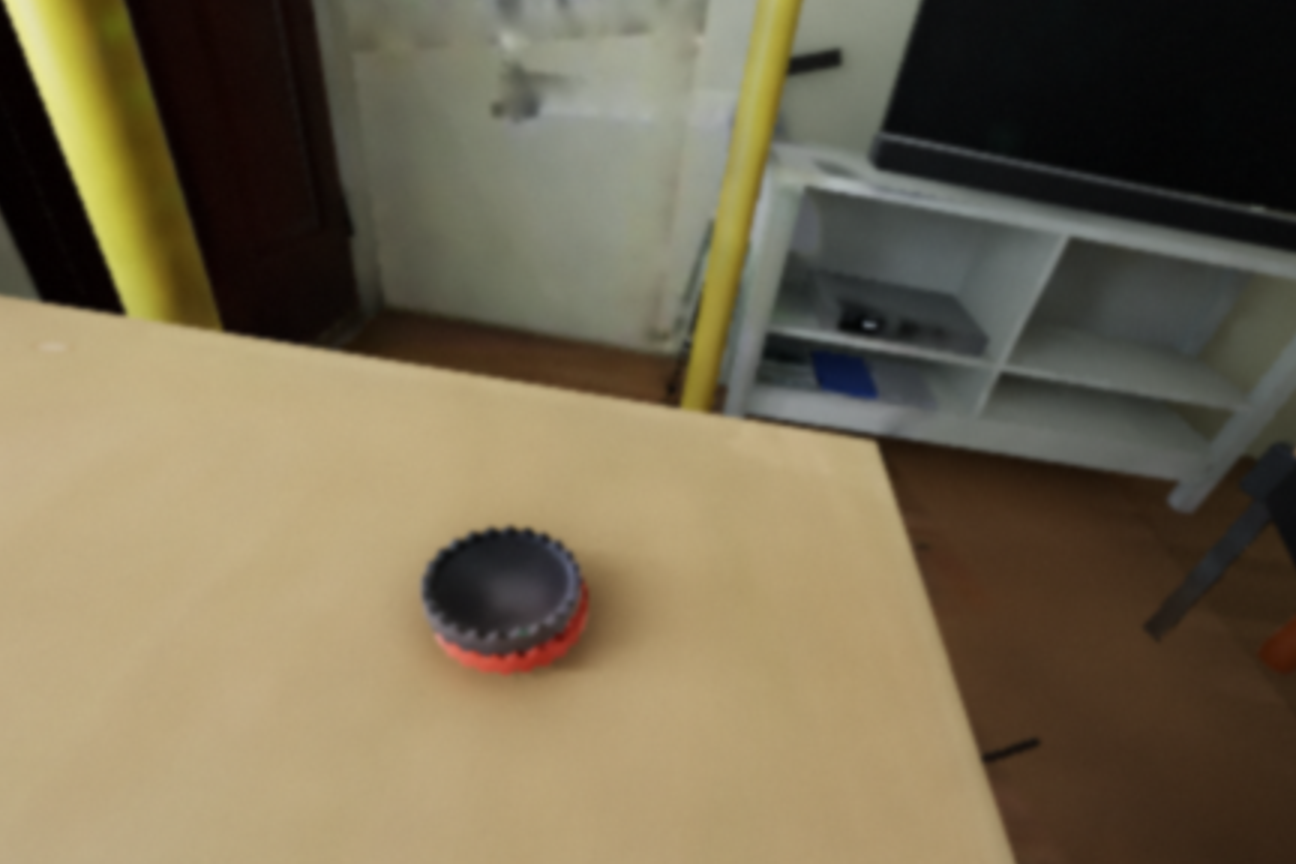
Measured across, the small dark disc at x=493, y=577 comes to 32mm.
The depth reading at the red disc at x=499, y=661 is 126mm.
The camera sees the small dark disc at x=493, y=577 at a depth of 136mm.
